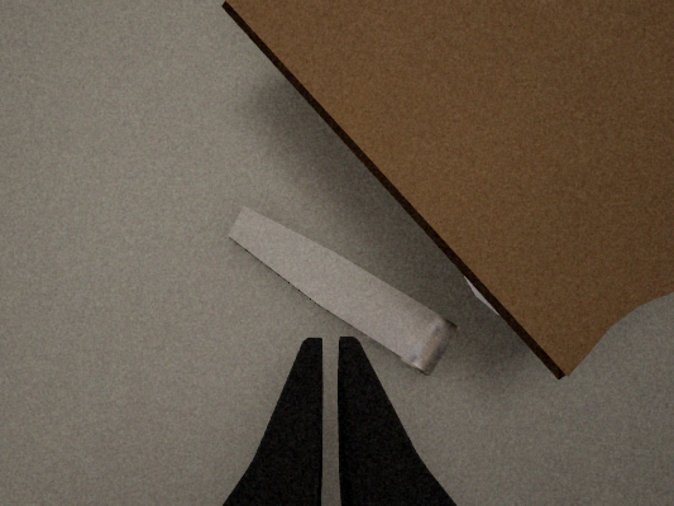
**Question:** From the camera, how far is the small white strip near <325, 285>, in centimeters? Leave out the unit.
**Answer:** 14.0

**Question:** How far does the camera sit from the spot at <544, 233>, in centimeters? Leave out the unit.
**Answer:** 10.0

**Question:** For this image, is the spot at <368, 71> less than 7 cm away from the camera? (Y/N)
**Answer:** N

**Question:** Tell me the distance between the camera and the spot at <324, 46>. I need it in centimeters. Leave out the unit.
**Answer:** 11.3

